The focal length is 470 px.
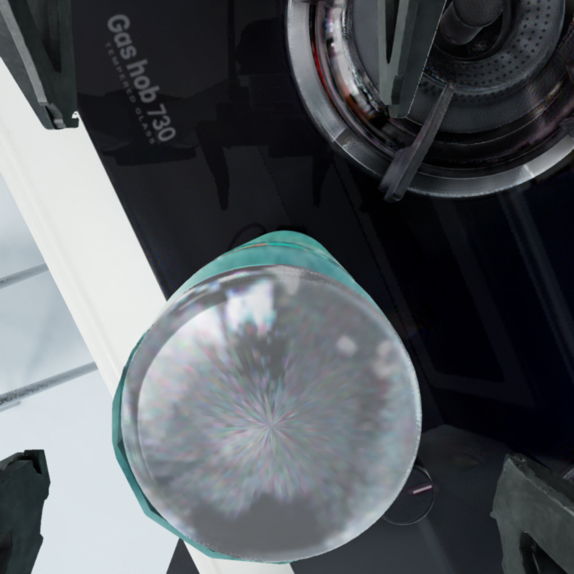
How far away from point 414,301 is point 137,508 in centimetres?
110.9

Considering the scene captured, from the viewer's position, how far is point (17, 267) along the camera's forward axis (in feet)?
3.627

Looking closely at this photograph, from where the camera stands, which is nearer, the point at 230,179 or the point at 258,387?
the point at 258,387

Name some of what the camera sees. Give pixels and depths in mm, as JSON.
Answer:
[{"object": "gas hob", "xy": [400, 170], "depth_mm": 257}]

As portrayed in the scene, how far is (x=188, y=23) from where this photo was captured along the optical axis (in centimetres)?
29.4

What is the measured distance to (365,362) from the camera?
8.6 cm

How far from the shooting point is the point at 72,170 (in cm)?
31.1

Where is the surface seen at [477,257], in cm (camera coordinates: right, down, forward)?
(12.5, -2.0, 30.8)

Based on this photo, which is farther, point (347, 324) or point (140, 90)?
point (140, 90)

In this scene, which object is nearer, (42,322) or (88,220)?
(88,220)

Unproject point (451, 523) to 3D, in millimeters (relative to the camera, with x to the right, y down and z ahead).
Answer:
(115, 165, 326)

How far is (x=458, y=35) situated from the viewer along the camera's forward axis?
0.932 ft

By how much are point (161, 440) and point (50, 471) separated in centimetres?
127.9

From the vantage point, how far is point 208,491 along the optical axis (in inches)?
3.46

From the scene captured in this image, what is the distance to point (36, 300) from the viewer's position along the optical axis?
3.652ft

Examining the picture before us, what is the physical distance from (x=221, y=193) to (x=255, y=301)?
232 millimetres

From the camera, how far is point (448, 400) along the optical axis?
0.318 meters

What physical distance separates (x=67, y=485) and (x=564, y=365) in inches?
47.18
